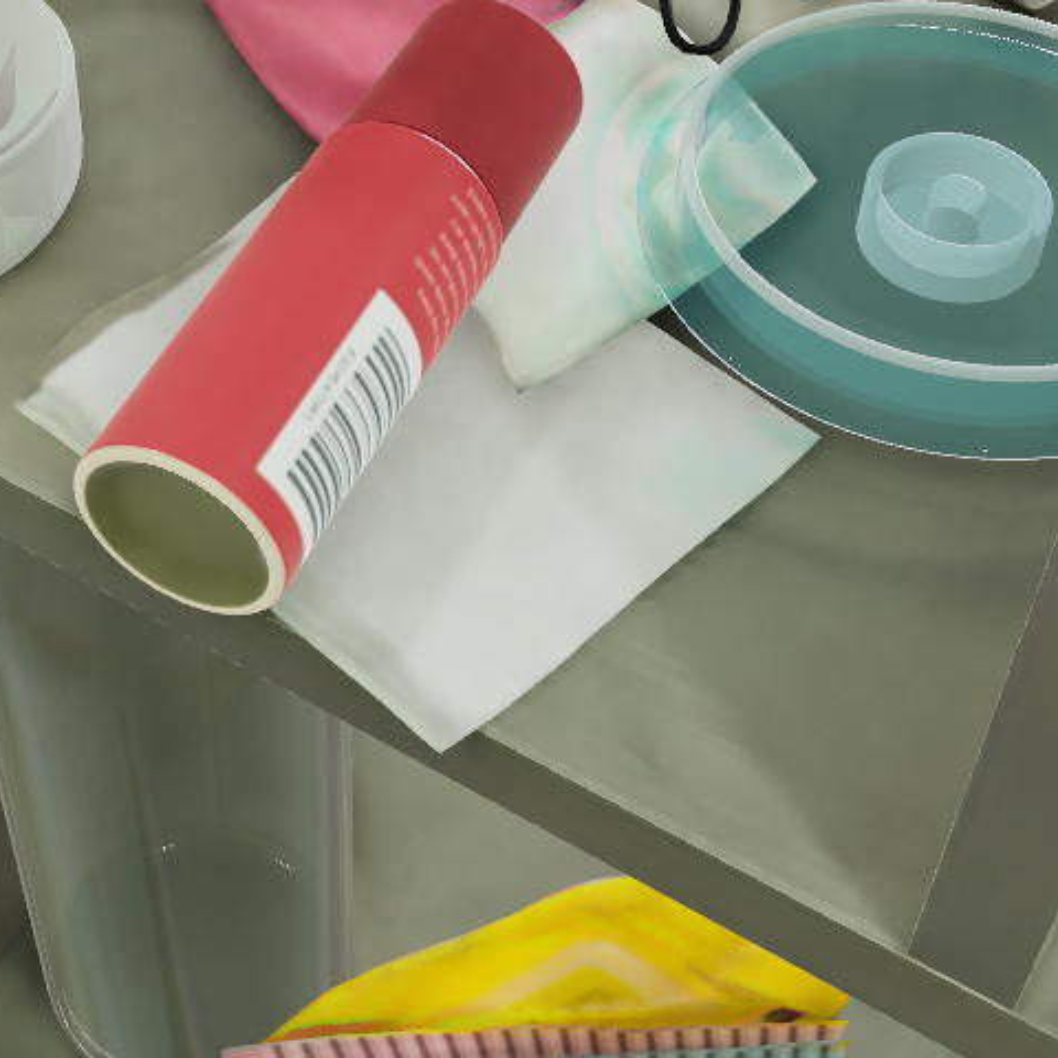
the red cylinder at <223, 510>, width about 3.5 cm
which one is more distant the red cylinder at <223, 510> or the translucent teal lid the translucent teal lid
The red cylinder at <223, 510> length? about 8.5 cm
